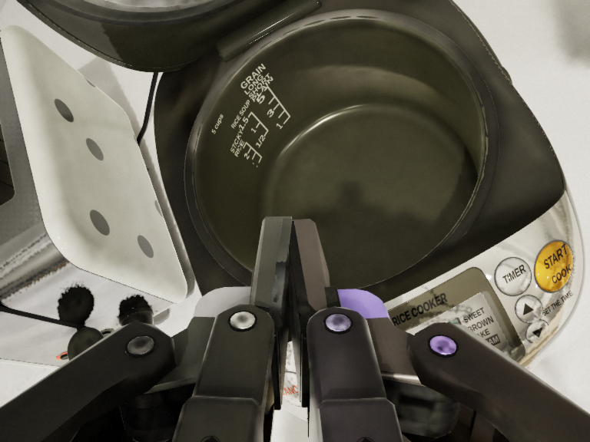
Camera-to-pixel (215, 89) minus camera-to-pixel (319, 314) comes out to 30.3 cm.
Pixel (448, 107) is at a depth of 42.7 cm.
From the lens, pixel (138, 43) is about 39.3 cm away.
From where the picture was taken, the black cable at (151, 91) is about 61.2 cm away.
